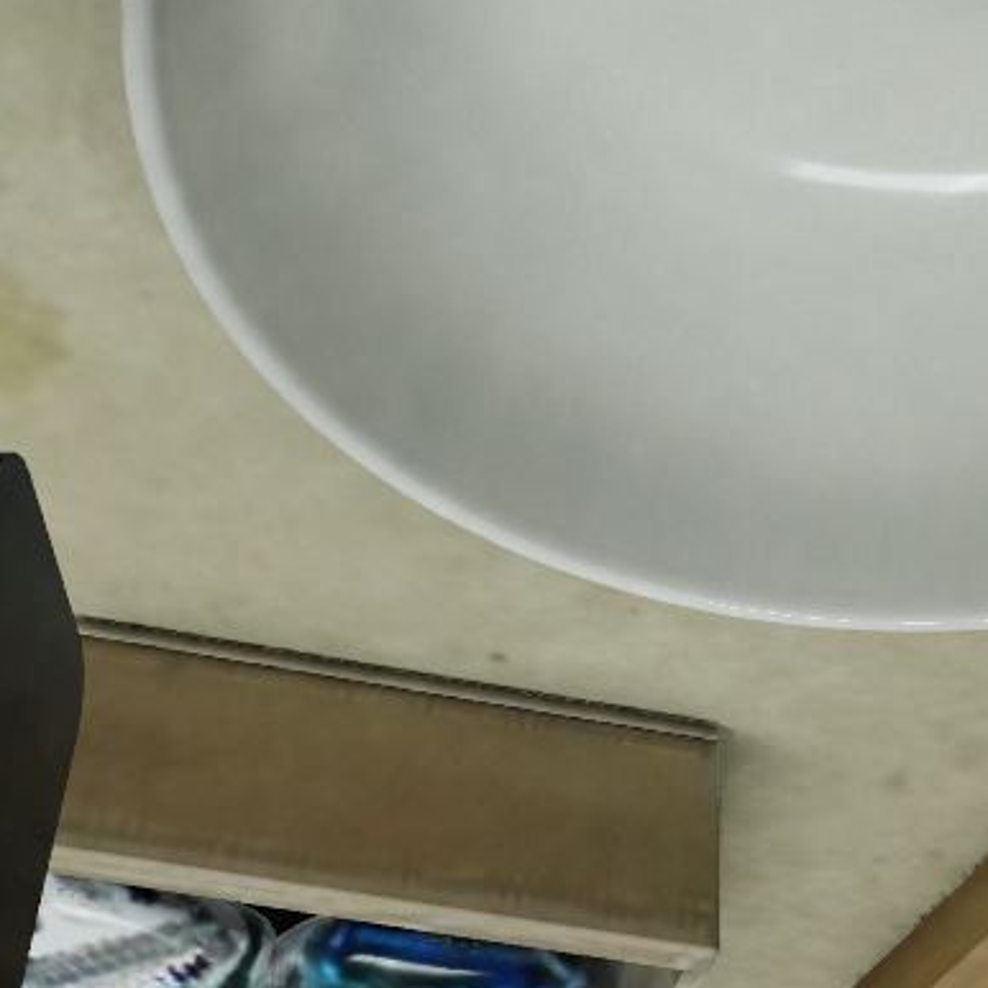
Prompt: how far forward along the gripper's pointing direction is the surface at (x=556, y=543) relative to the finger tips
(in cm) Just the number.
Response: 6.7

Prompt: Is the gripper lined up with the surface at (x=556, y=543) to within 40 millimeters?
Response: No.

